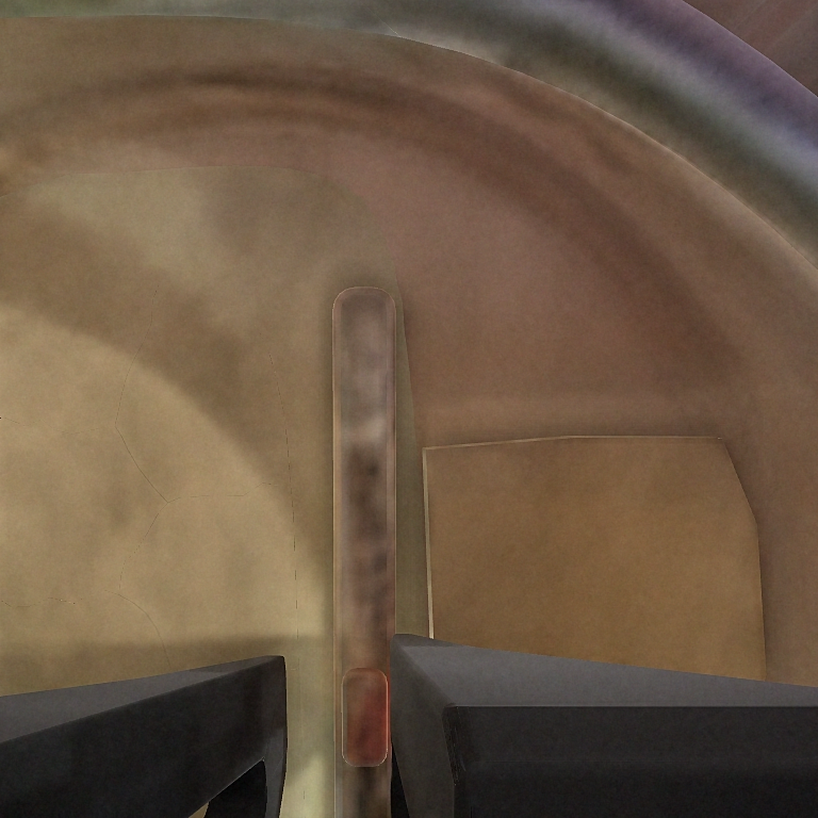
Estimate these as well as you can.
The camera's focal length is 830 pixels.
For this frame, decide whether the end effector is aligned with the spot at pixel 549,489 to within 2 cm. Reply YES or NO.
NO

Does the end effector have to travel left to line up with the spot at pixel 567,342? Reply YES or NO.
NO

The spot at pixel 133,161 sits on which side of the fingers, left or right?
left

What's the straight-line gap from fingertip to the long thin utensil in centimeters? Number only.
1.0

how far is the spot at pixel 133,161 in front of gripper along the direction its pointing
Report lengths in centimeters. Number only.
1.9

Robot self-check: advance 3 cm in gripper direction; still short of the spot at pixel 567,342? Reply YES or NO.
NO

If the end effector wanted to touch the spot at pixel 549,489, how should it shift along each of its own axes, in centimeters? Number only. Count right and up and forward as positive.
2.7, 2.4, 1.1

